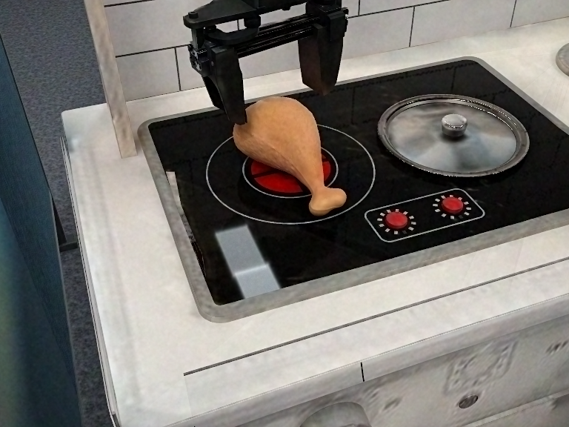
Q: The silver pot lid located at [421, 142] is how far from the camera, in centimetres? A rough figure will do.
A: 43
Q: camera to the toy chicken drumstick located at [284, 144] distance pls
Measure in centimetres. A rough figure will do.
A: 38
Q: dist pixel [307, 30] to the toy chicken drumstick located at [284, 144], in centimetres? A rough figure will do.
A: 7
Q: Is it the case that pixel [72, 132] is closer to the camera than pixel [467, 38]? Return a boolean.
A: True
